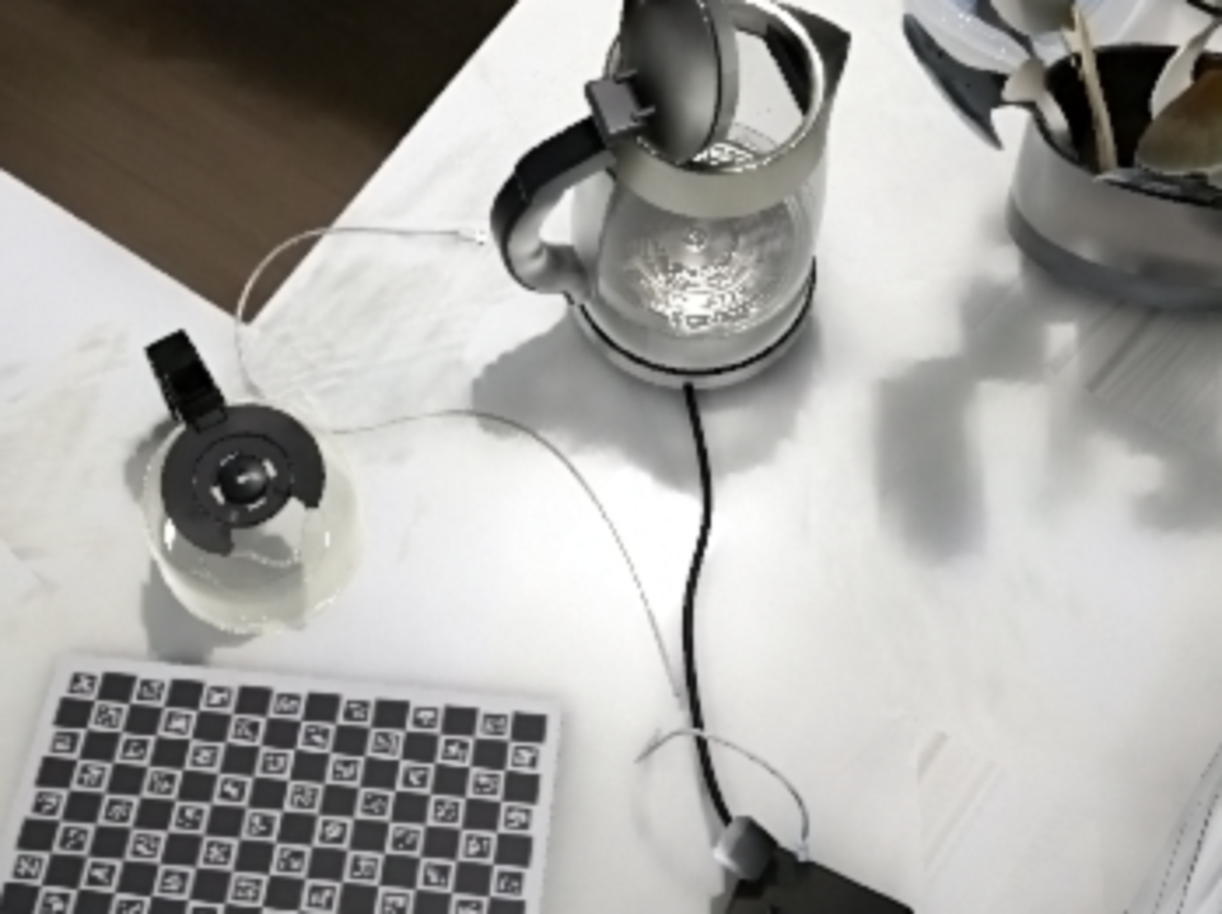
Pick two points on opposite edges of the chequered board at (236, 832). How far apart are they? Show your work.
Real size ~ 29.7 cm
Edges: (11, 809), (545, 864)
Size in the image = sqrt((545 - 11)**2 + (864 - 809)**2) = 537 px
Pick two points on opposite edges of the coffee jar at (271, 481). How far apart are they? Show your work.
Real size ~ 12.1 cm
Edges: (144, 481), (356, 481)
Size in the image = 356 - 144 = 212 px
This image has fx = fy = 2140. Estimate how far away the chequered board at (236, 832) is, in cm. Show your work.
Distance from the camera = focal length * real size / size in the image = 2140 * 29.7 / 537 = 118.4 cm
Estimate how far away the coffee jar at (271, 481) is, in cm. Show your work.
Distance from the camera = focal length * real size / size in the image = 2140 * 12.1 / 212 = 122.1 cm
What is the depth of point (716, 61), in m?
1.081
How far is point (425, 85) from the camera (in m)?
2.509
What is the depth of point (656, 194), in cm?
116.5
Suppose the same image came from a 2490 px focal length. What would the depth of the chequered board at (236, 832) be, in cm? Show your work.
Distance from the camera = focal length * real size / size in the image = 2490 * 29.7 / 537 = 137.7 cm
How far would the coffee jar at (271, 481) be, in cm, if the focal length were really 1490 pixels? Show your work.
Distance from the camera = focal length * real size / size in the image = 1490 * 12.1 / 212 = 85.0 cm
